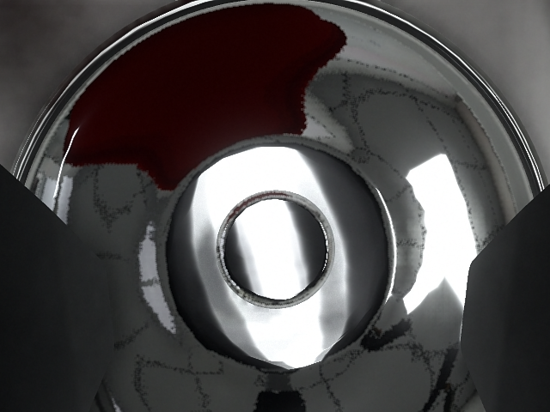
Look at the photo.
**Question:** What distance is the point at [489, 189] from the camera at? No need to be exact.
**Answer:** About 11 centimetres.

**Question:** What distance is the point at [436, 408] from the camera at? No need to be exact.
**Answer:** About 10 centimetres.

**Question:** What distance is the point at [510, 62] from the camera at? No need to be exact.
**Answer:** About 12 centimetres.

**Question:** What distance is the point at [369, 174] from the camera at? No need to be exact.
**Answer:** About 10 centimetres.

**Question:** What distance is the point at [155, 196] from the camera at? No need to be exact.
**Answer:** About 10 centimetres.

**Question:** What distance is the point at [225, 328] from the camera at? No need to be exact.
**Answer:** About 10 centimetres.

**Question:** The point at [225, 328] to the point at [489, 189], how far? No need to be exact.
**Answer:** 5 centimetres or so.

